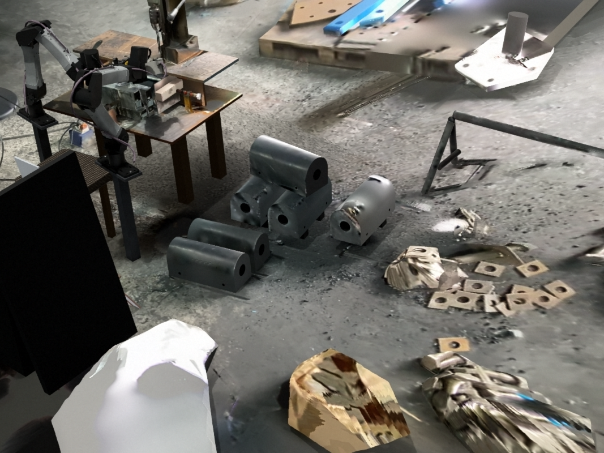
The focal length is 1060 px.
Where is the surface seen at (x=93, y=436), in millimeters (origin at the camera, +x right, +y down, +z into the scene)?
(-627, 632, 3189)

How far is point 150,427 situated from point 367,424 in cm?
68.2

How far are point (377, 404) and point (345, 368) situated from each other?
210 mm

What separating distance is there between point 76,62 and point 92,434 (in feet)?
5.53

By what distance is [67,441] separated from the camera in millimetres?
3180

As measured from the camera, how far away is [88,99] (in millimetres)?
3793

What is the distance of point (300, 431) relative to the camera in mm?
3390

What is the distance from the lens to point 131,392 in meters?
3.34

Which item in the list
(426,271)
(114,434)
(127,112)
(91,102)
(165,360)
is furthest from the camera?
(127,112)

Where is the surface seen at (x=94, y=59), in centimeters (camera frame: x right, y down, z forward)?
(-81.9, -65.9, 418.4)

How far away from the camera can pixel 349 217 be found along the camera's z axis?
416.2cm

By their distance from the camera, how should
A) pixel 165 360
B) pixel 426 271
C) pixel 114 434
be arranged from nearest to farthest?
pixel 114 434 → pixel 165 360 → pixel 426 271

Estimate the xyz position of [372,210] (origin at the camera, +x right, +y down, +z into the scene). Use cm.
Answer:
(28.1, -6.5, 422.9)

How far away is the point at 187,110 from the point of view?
14.603ft

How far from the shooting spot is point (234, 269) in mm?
4040

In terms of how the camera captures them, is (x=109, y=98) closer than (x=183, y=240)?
No

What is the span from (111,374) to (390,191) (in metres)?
1.48

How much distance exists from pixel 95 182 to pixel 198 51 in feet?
2.54

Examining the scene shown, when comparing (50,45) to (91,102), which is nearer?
(91,102)

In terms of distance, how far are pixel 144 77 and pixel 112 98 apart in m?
0.42

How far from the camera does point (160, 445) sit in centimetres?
315.8

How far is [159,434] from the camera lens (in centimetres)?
319.7
